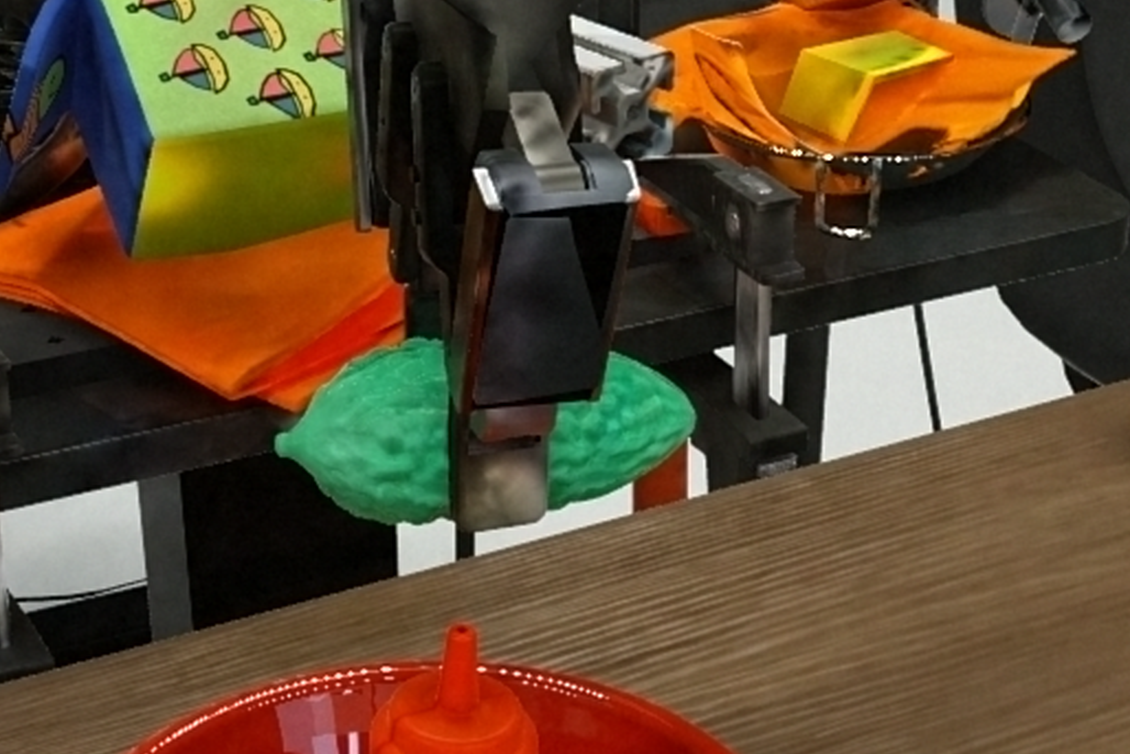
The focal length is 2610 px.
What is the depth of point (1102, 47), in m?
1.264
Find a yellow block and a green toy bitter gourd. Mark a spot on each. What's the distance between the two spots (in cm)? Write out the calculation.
Yellow block: at (849, 78), depth: about 99.0 cm
Green toy bitter gourd: at (377, 436), depth: about 57.5 cm
Offset across the image: about 19.7 cm
Depth offset = 99.0 - 57.5 = 41.5 cm
Distance = sqrt(offset across the image^2 + depth offset^2) = sqrt(19.7^2 + 41.5^2) = 45.9 cm
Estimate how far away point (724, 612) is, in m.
0.755
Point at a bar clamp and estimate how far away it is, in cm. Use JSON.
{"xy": [5, 640], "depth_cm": 77.1}
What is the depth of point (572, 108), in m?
0.525
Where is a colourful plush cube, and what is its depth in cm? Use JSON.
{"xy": [146, 71], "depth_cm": 77.6}
